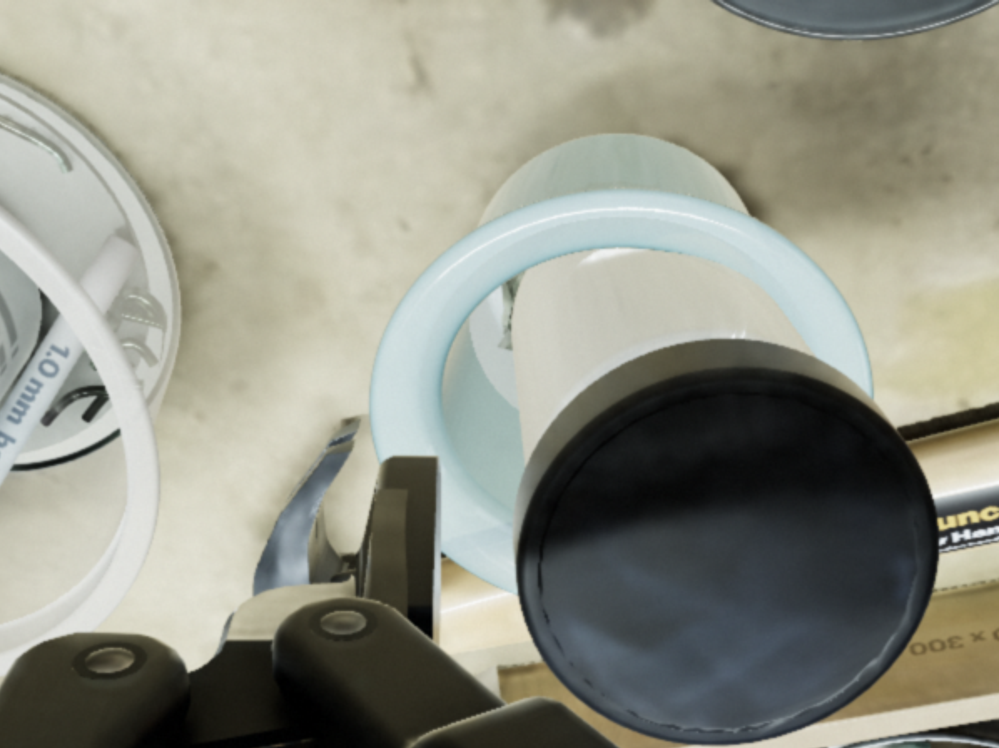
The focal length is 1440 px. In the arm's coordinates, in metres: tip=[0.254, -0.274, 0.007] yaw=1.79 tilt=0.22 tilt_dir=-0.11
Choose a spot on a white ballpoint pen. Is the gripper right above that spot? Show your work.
White ballpoint pen: pixel (40, 388)
Where the gripper would land: (707, 272)
Gap right in the picture ≈ -0.122 m
Gap up in the picture ≈ -0.046 m
Picture right, in the arm's axes = (cos(yaw), sin(yaw)) = (cos(1.79), sin(1.79)) = (-0.217, 0.976)
Picture up, in the arm's axes = (-sin(yaw), cos(yaw)) = (-0.976, -0.217)
Move = gap right * picture right + gap up * picture up = -0.122 * (-0.217, 0.976) + (-0.046) * (-0.976, -0.217) = (0.071, -0.109) m
Goal = tip + move = (0.254, -0.274) + (0.071, -0.109) = (0.325, -0.383) m
Distance to move = sqrt(0.071^2 + (-0.109)^2) = 0.130 m
Lined up (within 0.02 m)? 0.130 >= 0.02, so no
